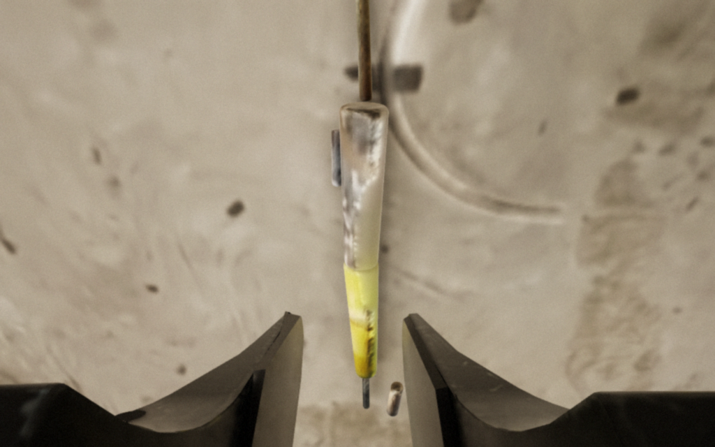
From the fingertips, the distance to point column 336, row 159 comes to 56 millimeters.
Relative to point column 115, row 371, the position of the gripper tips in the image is higher.
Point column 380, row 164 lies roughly 52 millimeters from the fingertips.
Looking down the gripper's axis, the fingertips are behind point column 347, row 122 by 51 millimeters.
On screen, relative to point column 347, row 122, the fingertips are lower.
